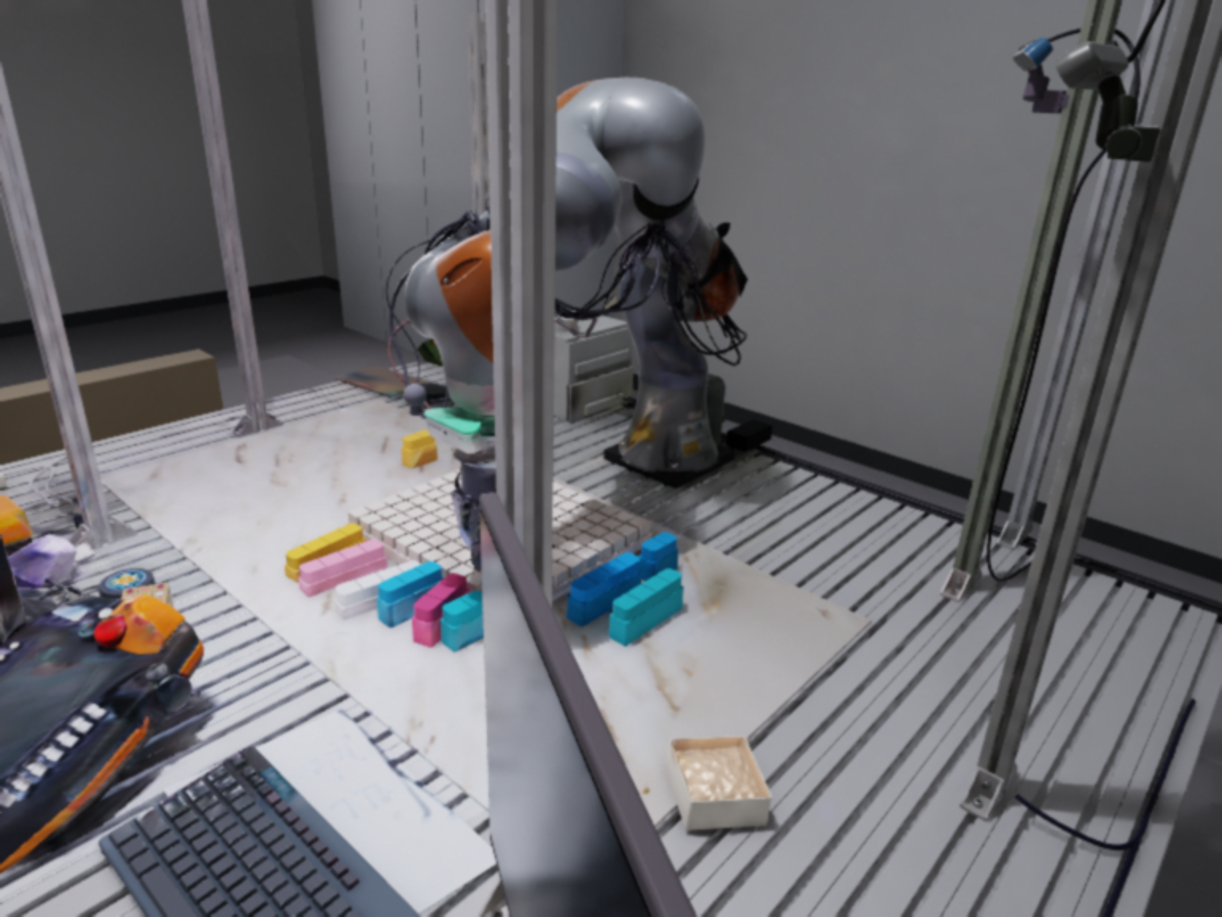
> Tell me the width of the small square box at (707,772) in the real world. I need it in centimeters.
9.7 cm
